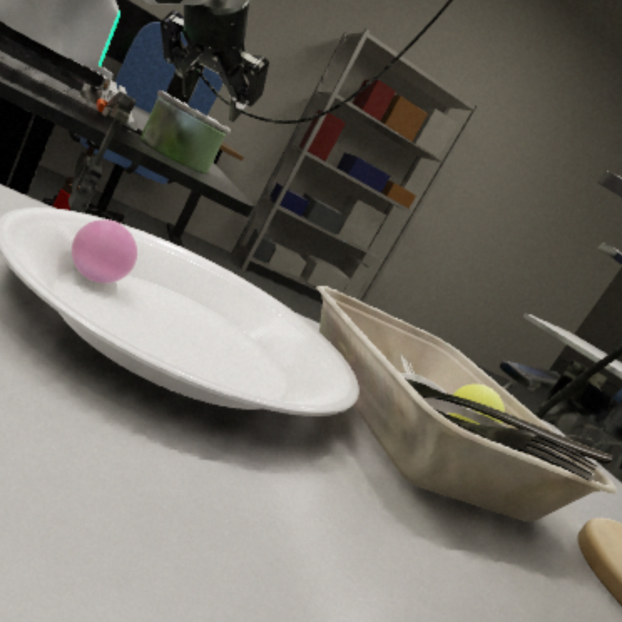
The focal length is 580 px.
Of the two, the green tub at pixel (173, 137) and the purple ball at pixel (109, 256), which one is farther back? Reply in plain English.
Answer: The green tub is farther.
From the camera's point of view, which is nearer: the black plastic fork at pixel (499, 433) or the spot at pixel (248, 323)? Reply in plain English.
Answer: Should be the black plastic fork at pixel (499, 433).
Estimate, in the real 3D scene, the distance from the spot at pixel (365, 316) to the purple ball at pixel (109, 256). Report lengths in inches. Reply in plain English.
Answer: Just about 9in.
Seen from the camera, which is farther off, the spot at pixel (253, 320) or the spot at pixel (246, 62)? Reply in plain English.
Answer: The spot at pixel (246, 62) is further away.
